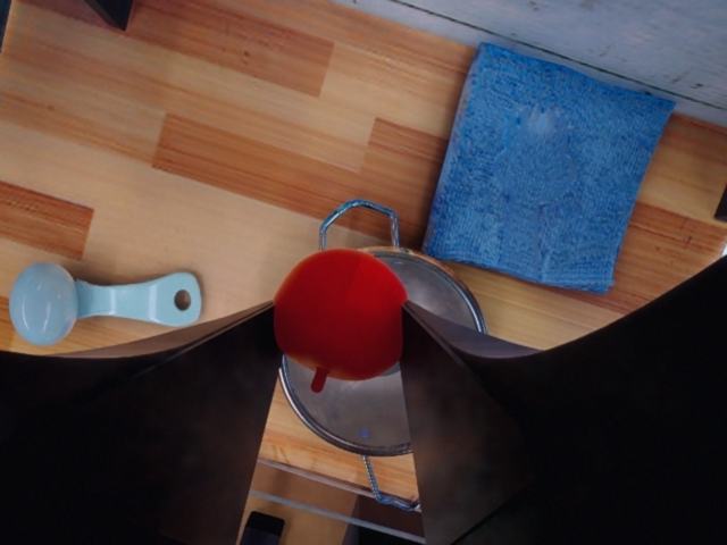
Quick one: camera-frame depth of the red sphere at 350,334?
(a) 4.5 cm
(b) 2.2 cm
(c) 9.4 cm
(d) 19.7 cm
(c)
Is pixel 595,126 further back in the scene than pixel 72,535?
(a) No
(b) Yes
(b)
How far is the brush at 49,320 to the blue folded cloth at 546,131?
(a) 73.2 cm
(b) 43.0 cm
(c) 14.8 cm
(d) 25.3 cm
(d)
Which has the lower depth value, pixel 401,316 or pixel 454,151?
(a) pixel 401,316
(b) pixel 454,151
(a)
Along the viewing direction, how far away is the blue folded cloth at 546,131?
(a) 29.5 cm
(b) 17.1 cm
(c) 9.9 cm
(b)
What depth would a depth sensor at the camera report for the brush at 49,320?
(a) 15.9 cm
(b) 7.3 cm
(a)
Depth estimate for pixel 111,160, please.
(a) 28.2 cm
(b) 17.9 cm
(b)
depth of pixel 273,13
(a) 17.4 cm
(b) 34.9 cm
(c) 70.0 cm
(a)
